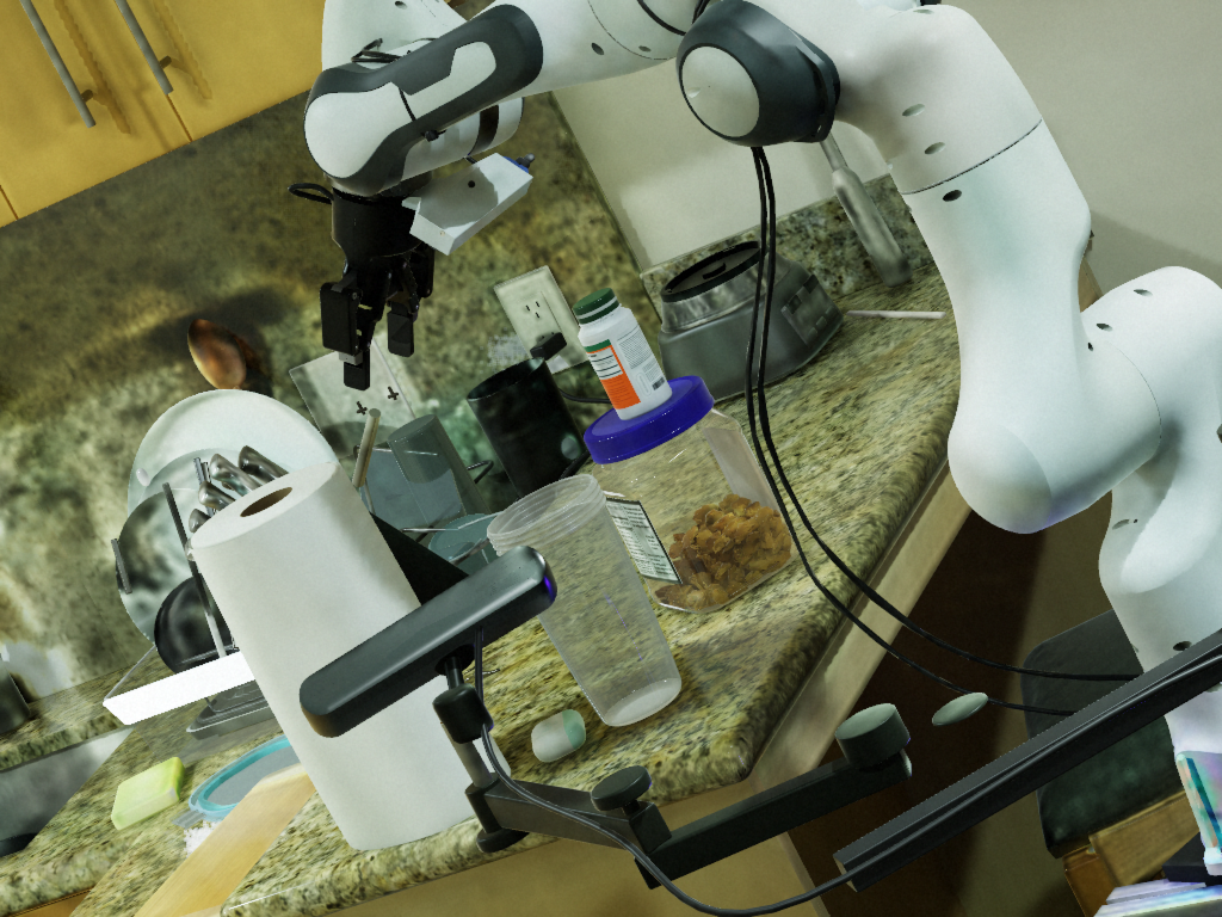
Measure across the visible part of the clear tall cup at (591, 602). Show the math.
Real size ≈ 20.6 cm
Endpoints: (533, 492), (652, 715)
Size in the image = √((652 − 533)² + (715 − 492)²) = 253 px
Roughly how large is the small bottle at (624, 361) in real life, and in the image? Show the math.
Real size ≈ 8.9 cm
Endpoints: (602, 317), (649, 411)
Size in the image = √((649 − 602)² + (411 − 317)²) = 105 px
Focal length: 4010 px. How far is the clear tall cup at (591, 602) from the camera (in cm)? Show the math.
Depth = focal length × real size ÷ size in the image = 4010 × 20.6 ÷ 253 = 326.5 cm
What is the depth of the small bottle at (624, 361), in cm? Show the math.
Depth = focal length × real size ÷ size in the image = 4010 × 8.9 ÷ 105 = 339.9 cm
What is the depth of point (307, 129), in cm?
302.7
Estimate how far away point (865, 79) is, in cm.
272.2
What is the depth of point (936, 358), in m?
3.809
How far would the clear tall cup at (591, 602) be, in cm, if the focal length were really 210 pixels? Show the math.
Depth = focal length × real size ÷ size in the image = 210 × 20.6 ÷ 253 = 17.1 cm
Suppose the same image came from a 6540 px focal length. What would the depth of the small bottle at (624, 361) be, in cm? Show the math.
Depth = focal length × real size ÷ size in the image = 6540 × 8.9 ÷ 105 = 554.3 cm
